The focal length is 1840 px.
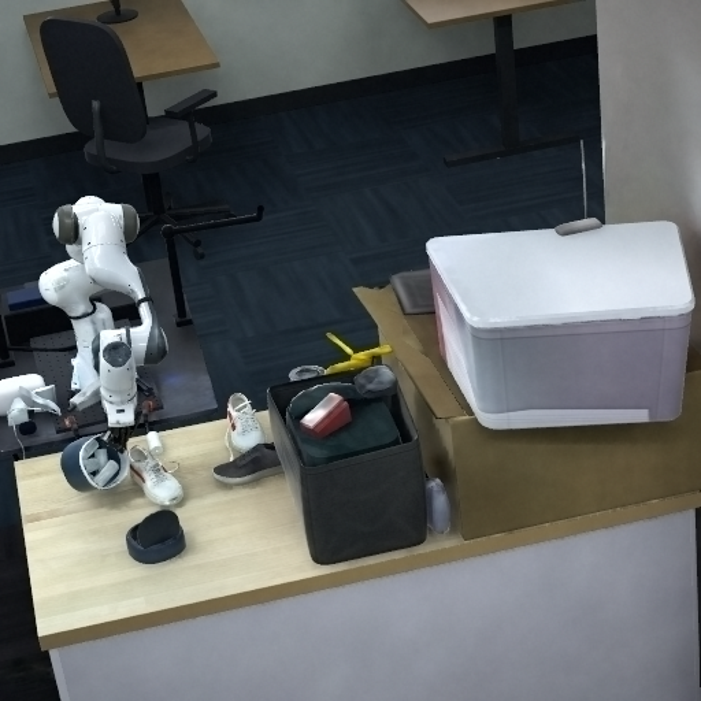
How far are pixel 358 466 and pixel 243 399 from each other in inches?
31.24

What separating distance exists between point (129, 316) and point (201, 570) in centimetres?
143.4

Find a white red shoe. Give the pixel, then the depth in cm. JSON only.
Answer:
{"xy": [158, 485], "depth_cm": 463.3}

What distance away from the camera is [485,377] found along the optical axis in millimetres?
4065

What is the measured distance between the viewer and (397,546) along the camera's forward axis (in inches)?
170.64

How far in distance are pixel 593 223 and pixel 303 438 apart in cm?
84.4

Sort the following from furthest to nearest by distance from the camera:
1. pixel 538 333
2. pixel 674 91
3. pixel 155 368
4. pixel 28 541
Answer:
pixel 155 368, pixel 28 541, pixel 674 91, pixel 538 333

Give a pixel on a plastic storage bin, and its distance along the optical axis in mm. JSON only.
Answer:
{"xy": [548, 351], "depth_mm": 4010}

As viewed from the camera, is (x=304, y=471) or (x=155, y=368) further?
(x=155, y=368)

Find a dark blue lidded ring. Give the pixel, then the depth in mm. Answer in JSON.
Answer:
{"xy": [163, 525], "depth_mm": 4376}

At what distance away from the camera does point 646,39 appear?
4.358m

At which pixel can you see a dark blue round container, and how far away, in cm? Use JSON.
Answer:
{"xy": [74, 456], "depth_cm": 459.2}

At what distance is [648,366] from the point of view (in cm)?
401.5

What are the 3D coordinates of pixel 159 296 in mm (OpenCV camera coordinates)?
(-596, -169, 5745)

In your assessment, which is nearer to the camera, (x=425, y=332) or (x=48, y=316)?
(x=425, y=332)

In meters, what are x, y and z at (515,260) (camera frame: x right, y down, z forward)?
(0.377, -0.205, 4.206)

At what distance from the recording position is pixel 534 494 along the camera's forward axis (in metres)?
4.330

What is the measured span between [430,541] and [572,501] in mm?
350

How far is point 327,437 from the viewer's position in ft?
14.042

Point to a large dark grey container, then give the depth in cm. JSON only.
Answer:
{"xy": [370, 470], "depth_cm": 422.8}

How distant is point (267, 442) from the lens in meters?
4.843

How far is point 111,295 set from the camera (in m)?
5.657
